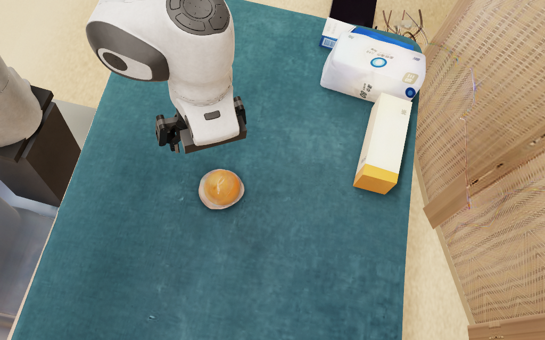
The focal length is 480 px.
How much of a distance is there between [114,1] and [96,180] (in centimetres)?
50.4

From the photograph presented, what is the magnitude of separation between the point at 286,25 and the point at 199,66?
27.42 inches

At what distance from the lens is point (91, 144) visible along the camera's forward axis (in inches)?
39.66

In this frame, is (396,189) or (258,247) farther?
(396,189)

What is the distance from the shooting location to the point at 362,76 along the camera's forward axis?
106.4 cm

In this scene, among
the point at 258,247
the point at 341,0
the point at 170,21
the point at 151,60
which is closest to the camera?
the point at 170,21

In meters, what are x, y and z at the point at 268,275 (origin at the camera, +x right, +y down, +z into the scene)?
(-0.008, 0.208, 0.940)

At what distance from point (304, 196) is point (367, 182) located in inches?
5.37

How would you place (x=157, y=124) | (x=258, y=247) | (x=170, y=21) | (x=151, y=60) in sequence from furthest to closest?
(x=258, y=247) > (x=157, y=124) > (x=151, y=60) > (x=170, y=21)

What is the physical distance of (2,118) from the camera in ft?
2.988

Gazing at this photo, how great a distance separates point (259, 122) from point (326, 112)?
159mm

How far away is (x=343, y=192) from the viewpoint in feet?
3.390

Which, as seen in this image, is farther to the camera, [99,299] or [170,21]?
[99,299]

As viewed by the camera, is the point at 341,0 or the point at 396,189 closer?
the point at 396,189

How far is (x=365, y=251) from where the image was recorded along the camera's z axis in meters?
0.986

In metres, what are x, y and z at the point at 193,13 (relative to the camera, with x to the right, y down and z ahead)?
(-0.086, -0.171, 0.524)

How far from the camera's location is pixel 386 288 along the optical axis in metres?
0.959

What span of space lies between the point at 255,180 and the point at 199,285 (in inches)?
9.71

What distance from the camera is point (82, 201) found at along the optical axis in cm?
95.6

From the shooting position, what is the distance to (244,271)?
0.938m

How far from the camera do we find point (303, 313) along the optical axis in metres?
0.919

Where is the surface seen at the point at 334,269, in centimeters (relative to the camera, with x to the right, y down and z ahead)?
(12.4, 19.9, 96.2)

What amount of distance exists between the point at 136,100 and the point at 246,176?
0.301 meters
